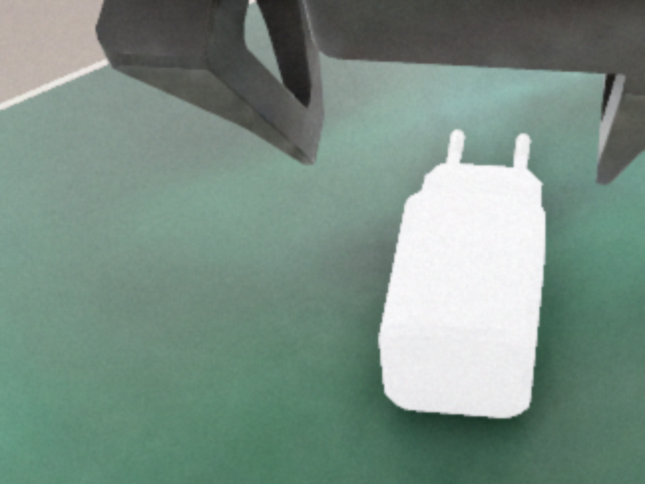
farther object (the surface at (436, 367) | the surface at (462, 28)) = surface at (436, 367)
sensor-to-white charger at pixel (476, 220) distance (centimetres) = 33.8
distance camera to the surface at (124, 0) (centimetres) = 23.1
